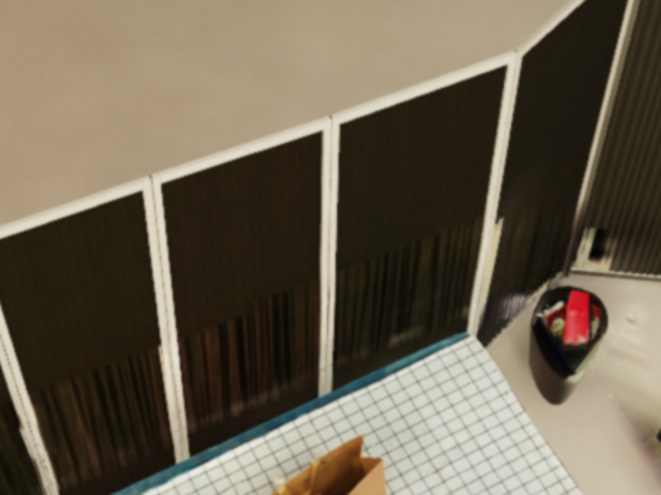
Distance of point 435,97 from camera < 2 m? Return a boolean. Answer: False
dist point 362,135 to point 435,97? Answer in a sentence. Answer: Point 435,97 lies at a distance from point 362,135 of about 0.21 m.
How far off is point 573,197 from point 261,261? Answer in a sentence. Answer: Point 573,197 lies at a distance from point 261,261 of about 1.36 m.
